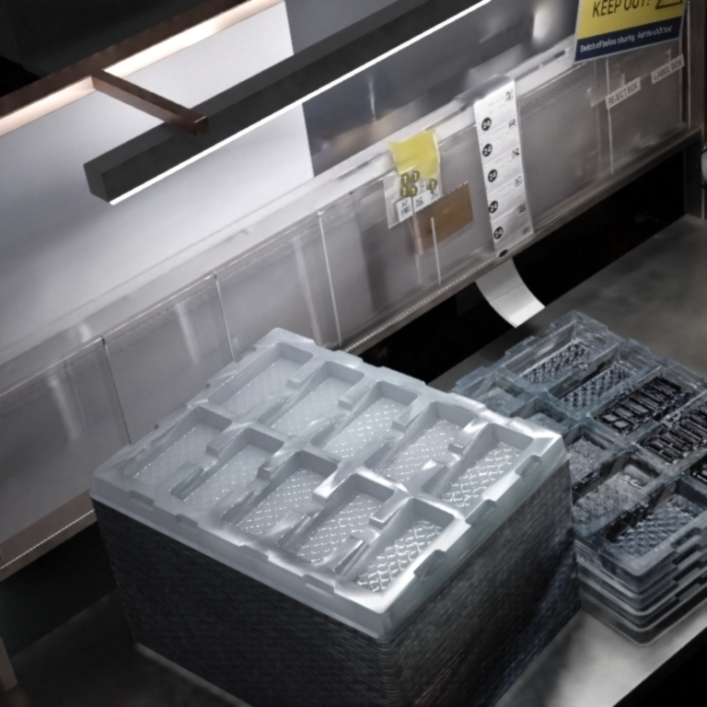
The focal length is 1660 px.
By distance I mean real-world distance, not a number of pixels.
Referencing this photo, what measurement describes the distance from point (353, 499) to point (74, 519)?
436mm

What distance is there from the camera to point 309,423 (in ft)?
7.543

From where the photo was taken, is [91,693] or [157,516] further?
[91,693]

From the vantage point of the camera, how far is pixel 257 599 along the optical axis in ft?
7.024

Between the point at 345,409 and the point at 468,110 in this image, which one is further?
the point at 468,110

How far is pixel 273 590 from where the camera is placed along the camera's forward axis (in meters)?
2.097

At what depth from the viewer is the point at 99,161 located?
76.91 inches

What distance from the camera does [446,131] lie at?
8.587 feet

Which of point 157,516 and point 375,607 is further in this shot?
point 157,516

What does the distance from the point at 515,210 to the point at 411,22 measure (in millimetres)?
652

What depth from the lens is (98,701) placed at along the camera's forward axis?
2370 millimetres

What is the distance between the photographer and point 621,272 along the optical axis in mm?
3062

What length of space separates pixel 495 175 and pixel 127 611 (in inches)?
36.16

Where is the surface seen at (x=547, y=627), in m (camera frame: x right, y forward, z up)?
(0.270, 2.315, -0.381)

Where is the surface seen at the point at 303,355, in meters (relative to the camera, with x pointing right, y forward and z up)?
(-0.074, 2.449, -0.003)

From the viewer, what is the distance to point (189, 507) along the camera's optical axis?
86.21 inches

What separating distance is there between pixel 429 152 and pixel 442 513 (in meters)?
0.695
